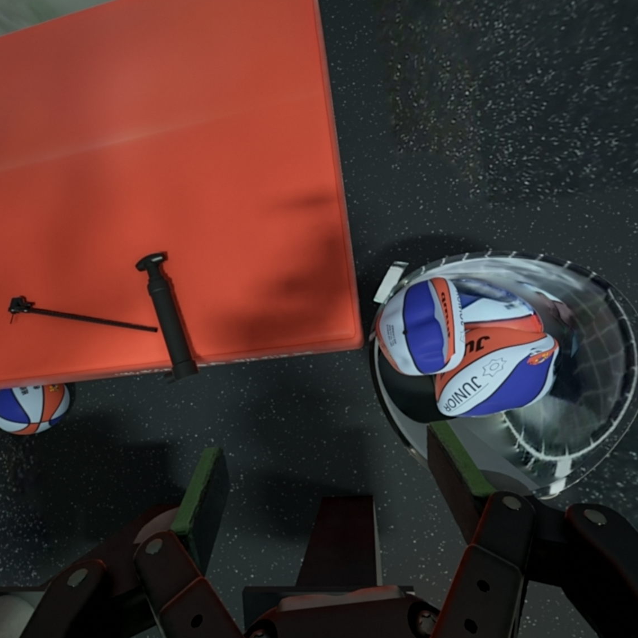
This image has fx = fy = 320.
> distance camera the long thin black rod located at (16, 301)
0.562 m.
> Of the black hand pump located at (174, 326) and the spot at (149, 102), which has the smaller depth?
The black hand pump located at (174, 326).
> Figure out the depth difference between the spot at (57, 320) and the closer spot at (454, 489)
0.447 m.
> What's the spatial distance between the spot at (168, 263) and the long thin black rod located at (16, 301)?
0.293 m.
